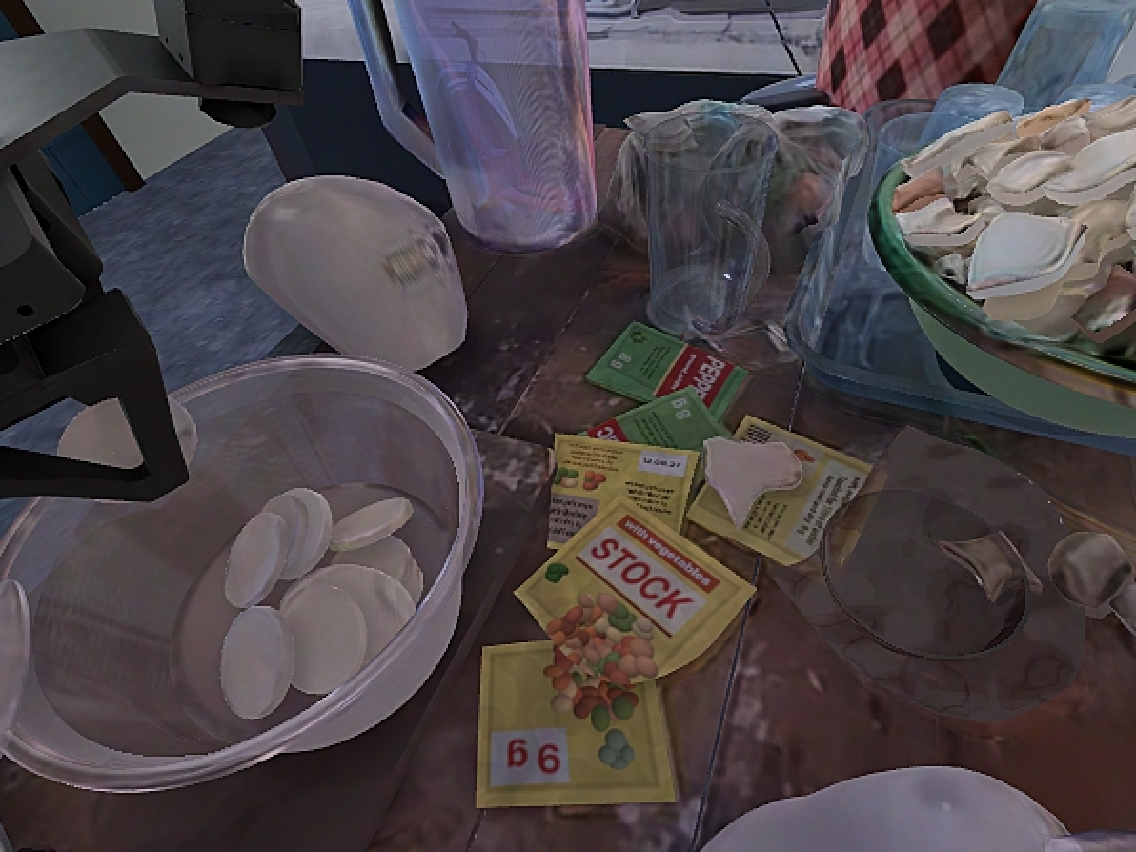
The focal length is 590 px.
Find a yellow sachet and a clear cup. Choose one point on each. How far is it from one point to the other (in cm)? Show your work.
Yellow sachet: pixel (614, 466), depth ≈ 33.5 cm
Clear cup: pixel (690, 263), depth ≈ 36.1 cm
Difference in the image plane ≈ 13.3 cm
Depth difference = 36.1 − 33.5 = 2.6 cm
Total distance = √(difference in the image plane² + depth difference²) = √(13.3² + 2.6²) = 13.6 cm
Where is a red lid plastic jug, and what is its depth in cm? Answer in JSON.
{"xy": [513, 134], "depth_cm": 41.0}
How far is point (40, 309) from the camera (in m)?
0.11
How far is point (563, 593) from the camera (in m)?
0.29
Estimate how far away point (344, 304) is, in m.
0.32
